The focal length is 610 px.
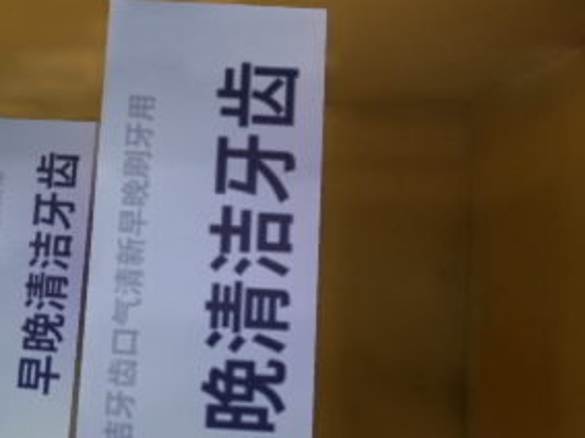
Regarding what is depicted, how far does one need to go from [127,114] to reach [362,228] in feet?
0.790

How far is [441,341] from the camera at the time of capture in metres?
0.347

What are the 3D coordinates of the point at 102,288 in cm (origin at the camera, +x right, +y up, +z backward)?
(-4.1, -1.5, -12.7)

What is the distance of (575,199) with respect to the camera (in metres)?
0.255

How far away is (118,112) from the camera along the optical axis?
0.435ft

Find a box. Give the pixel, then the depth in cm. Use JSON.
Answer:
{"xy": [168, 432], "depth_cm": 12.4}

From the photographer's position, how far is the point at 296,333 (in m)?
0.128

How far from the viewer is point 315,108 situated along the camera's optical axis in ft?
0.442

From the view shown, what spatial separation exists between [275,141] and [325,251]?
0.229m

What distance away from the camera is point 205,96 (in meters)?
0.134

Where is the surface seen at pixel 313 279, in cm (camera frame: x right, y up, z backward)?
(0.4, -1.3, -13.0)

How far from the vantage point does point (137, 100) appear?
13.3 centimetres

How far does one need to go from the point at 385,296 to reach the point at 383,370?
42 mm

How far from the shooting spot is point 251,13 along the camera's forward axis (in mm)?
137
